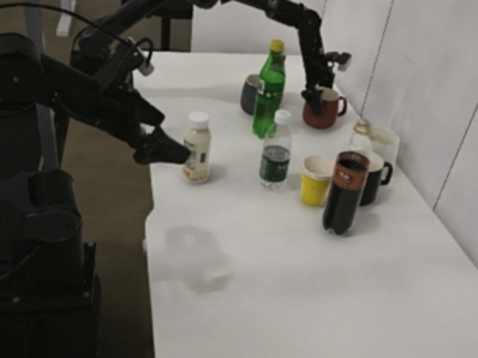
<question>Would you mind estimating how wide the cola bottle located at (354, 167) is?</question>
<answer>~2.4 inches.</answer>
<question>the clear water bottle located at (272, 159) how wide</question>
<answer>~2.3 inches.</answer>
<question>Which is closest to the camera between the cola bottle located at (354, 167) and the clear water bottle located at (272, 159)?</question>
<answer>The cola bottle.</answer>
